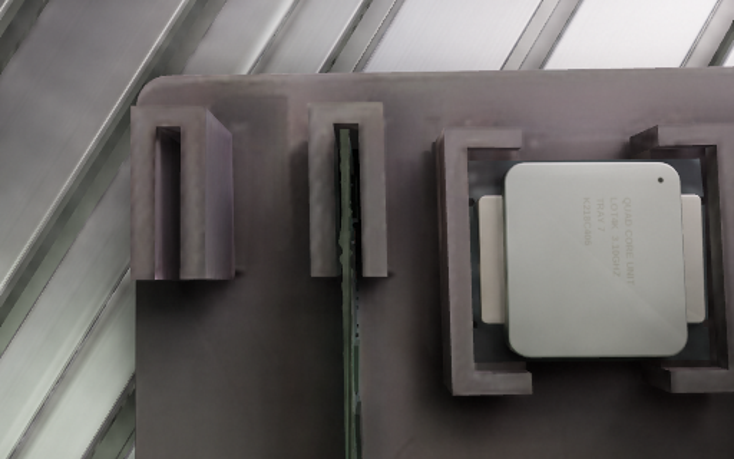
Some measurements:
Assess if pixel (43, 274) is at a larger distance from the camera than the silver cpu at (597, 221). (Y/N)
Y.
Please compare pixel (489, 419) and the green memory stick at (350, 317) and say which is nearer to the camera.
green memory stick at (350, 317)
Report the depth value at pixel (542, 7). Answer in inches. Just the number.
6.2
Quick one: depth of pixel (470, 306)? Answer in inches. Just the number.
4.7
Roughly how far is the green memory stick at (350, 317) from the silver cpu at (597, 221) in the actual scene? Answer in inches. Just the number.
2.3
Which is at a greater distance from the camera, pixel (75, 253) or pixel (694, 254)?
pixel (75, 253)
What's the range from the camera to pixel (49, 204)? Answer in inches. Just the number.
5.6
